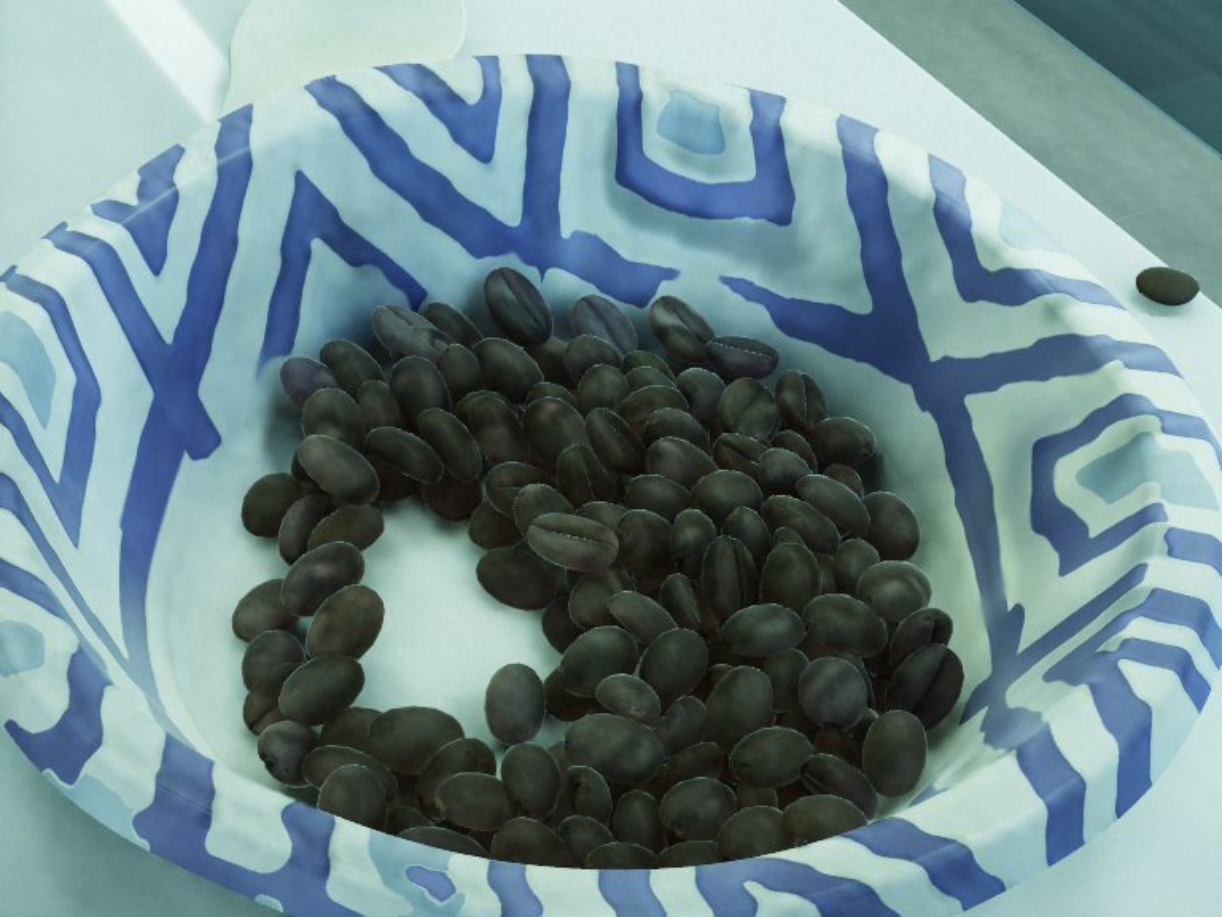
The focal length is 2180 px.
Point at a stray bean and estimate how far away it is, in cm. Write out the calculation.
Pixel: (1163, 288)
Edges: (1136, 285), (1199, 285)
Apparent size = 1199 - 1136 = 63 px
True size ≈ 1.0 cm
Depth = focal length · true size / apparent size = 2180 · 1.0 / 63 = 34.6 cm
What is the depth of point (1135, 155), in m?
1.940
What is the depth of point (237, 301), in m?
0.290
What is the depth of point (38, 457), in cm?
25.0
